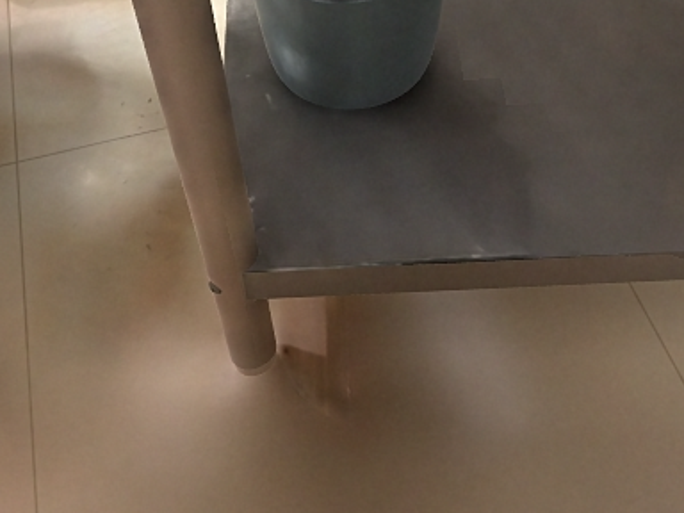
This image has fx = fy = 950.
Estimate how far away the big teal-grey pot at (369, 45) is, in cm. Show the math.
Actual size ≈ 15.8 cm
Edge pixels: (258, 16), (439, 14)
Size in the image = √((439 - 258)² + (16 - 14)²) = 181 px
Distance = focal length · actual size / size in the image = 950 · 15.8 / 181 = 82.9 cm
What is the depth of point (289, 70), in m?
0.858
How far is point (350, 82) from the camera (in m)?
0.837
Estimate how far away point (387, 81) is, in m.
0.845
